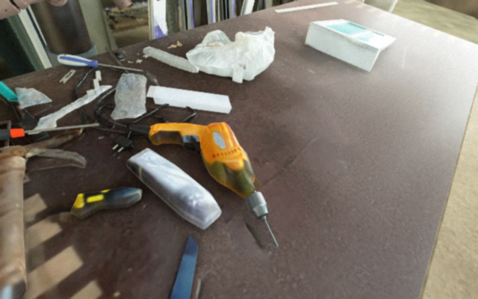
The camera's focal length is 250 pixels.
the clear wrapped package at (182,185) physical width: 7.4 cm
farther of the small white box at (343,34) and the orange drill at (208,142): the small white box
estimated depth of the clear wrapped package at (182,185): 51.0 cm
